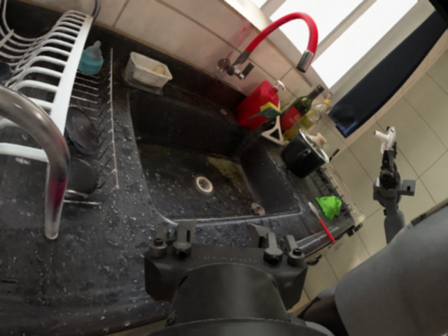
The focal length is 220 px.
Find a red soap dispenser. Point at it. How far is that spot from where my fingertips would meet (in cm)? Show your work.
Where the fingertips would meet: pixel (223, 224), depth: about 23.0 cm
Red soap dispenser: pixel (251, 107), depth: about 72.9 cm
Ahead = object depth - fingertip depth = 72.9 - 23.0 = 49.9 cm
Right of the fingertips: about 9.4 cm
Down from the fingertips: about -26.2 cm
Total distance = sqrt(ahead^2 + right^2 + down^2) = sqrt(49.9^2 + 9.4^2 + (-26.2)^2) = 57.1 cm
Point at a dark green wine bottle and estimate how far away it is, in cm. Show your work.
Pixel: (297, 110)
Edge pixels: (291, 103), (303, 116)
Apparent size = sqrt((303 - 291)^2 + (116 - 103)^2) = 18 px
Actual size: about 7.0 cm
Distance = focal length * actual size / apparent size = 220 * 7.0 / 18 = 85.6 cm
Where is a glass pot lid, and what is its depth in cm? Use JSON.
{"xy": [314, 141], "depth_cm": 79.2}
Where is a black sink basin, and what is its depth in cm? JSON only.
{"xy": [225, 136], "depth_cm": 75.4}
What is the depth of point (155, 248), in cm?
10.9
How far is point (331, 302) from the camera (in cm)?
35.6
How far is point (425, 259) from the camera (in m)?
0.209
